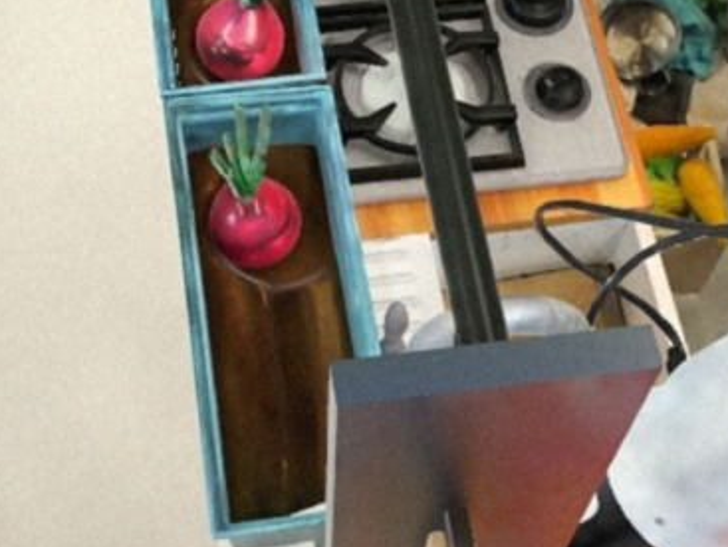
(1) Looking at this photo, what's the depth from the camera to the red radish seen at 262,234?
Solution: 0.80 m
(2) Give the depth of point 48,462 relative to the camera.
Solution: 1.48 m
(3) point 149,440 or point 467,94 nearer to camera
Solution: point 467,94
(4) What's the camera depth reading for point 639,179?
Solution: 1.01 m
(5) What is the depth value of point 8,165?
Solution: 1.64 m
